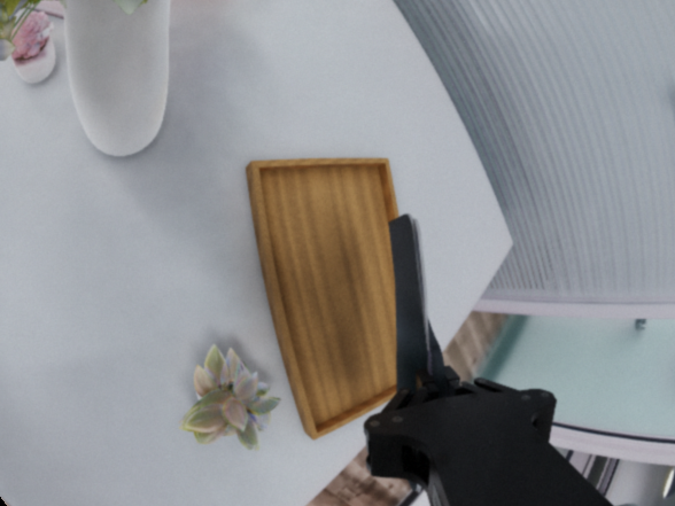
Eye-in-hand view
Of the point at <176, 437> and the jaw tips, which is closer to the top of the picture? The jaw tips.
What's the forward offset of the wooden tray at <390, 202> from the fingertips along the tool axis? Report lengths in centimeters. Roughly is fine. 25 centimeters.
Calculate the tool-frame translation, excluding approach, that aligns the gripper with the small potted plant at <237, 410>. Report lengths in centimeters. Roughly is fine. Left 16 centimeters, down 7 centimeters.
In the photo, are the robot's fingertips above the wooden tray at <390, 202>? No.
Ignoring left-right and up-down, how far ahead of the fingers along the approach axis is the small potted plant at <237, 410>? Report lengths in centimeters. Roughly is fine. 7 centimeters.
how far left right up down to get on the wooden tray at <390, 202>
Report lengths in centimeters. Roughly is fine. Left 0 centimeters, up 15 centimeters.
